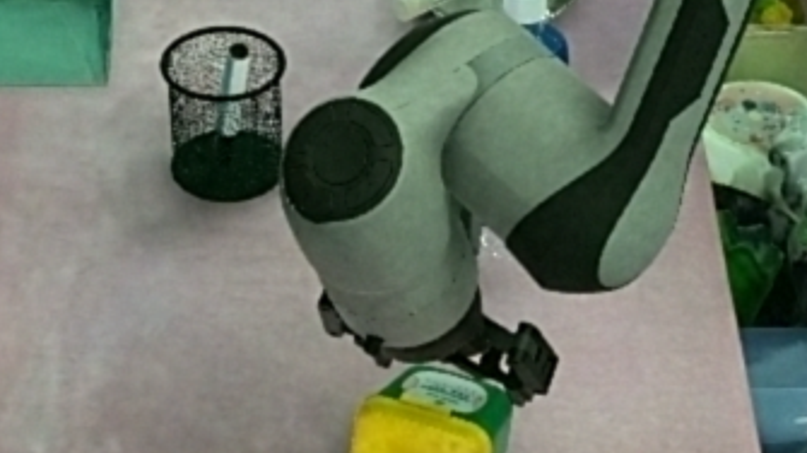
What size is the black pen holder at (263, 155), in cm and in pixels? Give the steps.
Real size ≈ 12.6 cm
Opposite edges: (222, 27), (222, 201)
Size in pixels = 201 − 27 = 174 px
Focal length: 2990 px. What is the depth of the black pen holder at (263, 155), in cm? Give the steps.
Depth = focal length × real size ÷ size in pixels = 2990 × 12.6 ÷ 174 = 216.5 cm
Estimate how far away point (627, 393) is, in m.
1.97
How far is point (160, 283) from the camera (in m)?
2.07
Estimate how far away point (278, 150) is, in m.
2.14
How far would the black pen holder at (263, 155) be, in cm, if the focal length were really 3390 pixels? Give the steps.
Depth = focal length × real size ÷ size in pixels = 3390 × 12.6 ÷ 174 = 245.5 cm
